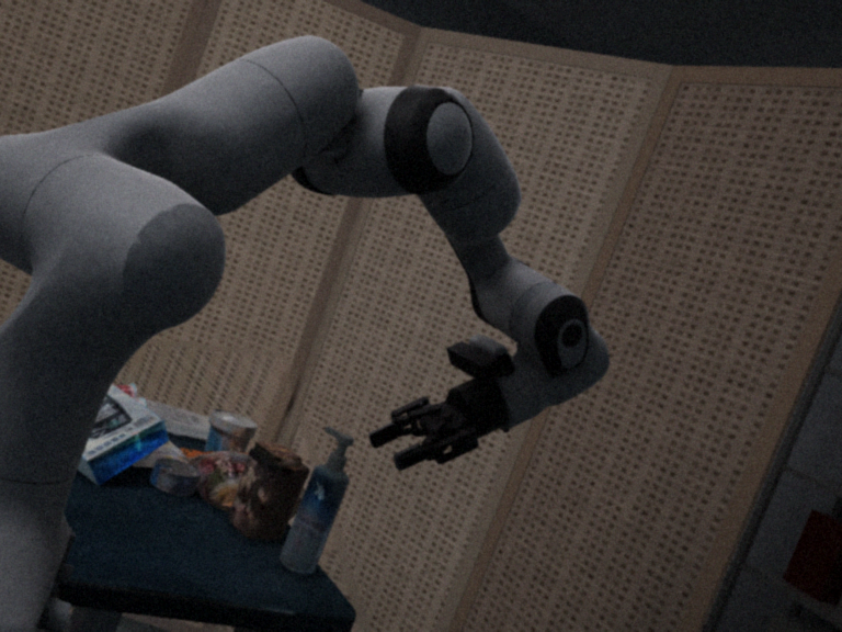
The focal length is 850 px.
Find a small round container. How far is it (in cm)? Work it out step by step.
Pixel: (166, 481)
Endpoints: (152, 469), (197, 484)
Size in pixels = √((197 - 152)² + (484 - 469)²) = 47 px
Real size ≈ 6.5 cm
Distance from the camera = focal length · real size / size in pixels = 850 · 6.5 / 47 = 117.6 cm
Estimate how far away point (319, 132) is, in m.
0.753
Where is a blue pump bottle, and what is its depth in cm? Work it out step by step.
Pixel: (299, 538)
Endpoints: (294, 571), (333, 470)
Size in pixels = √((333 - 294)² + (571 - 470)²) = 108 px
Real size ≈ 13.3 cm
Distance from the camera = focal length · real size / size in pixels = 850 · 13.3 / 108 = 104.7 cm
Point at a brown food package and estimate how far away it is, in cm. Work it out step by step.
Pixel: (266, 466)
Endpoints: (254, 538), (285, 445)
Size in pixels = √((285 - 254)² + (538 - 445)²) = 98 px
Real size ≈ 12.7 cm
Distance from the camera = focal length · real size / size in pixels = 850 · 12.7 / 98 = 110.2 cm
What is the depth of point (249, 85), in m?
0.707
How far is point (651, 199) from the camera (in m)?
1.670
